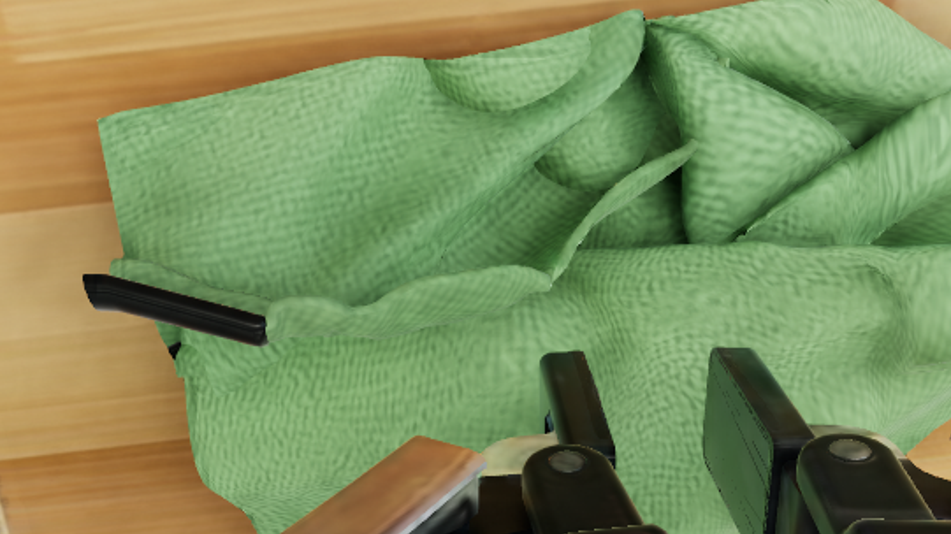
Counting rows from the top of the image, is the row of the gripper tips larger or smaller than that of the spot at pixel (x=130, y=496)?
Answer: The row number is smaller for the gripper tips.
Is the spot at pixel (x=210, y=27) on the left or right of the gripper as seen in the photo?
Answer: My answer: left.
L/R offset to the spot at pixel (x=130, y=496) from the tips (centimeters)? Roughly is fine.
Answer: For the spot at pixel (x=130, y=496): 12 cm to the left.
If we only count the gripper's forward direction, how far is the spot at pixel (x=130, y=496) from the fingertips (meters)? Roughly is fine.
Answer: I'd say 0.06 m.
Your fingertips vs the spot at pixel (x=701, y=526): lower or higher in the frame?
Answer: In the frame, the fingertips appear higher than the spot at pixel (x=701, y=526).
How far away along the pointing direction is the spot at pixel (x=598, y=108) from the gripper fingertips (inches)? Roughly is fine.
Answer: Around 2 in forward.
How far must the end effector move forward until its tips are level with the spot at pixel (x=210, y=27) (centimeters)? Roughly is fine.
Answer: That'd be 6 cm.
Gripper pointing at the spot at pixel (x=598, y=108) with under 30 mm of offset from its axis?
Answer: No.
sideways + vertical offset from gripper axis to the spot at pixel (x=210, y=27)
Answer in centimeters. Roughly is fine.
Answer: To center the spot at pixel (x=210, y=27) on the tool axis, the gripper moves 8 cm to the left and 6 cm up.
